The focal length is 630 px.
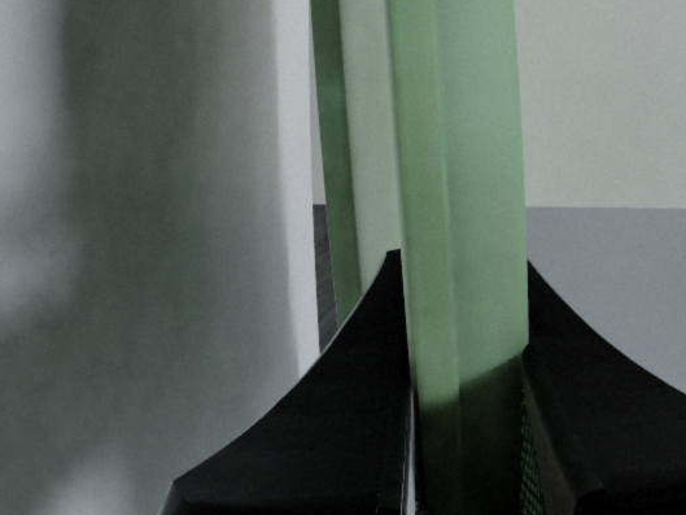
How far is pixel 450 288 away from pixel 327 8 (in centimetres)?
26.1

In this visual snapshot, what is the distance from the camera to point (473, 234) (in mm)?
72

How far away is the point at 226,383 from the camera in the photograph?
31.4 centimetres

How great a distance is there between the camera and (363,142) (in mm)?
238

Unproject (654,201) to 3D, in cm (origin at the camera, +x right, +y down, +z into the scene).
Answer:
(19.8, -3.4, 36.6)

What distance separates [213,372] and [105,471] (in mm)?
90

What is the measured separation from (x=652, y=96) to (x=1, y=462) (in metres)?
0.39

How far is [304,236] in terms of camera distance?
0.41m

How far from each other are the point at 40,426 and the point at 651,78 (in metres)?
0.38

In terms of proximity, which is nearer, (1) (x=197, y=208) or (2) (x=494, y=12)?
(2) (x=494, y=12)

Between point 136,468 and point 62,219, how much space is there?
0.348ft

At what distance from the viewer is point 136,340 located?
0.788 ft

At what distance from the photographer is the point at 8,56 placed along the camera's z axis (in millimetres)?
165

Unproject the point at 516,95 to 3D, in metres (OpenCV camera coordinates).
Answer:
(0.020, -0.019, 0.070)

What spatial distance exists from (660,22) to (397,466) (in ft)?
1.25

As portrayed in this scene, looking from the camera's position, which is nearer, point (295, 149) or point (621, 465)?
point (621, 465)

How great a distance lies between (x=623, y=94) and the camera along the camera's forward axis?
0.36 meters

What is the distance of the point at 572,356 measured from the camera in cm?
7.4

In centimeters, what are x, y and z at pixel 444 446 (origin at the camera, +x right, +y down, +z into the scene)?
(1.2, 2.4, 7.5)

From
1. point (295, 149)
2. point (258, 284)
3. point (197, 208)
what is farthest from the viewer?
point (295, 149)

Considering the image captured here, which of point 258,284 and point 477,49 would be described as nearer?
point 477,49

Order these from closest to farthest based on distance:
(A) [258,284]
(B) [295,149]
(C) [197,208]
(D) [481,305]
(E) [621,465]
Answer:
(E) [621,465], (D) [481,305], (C) [197,208], (A) [258,284], (B) [295,149]

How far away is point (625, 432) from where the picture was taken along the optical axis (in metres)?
0.06
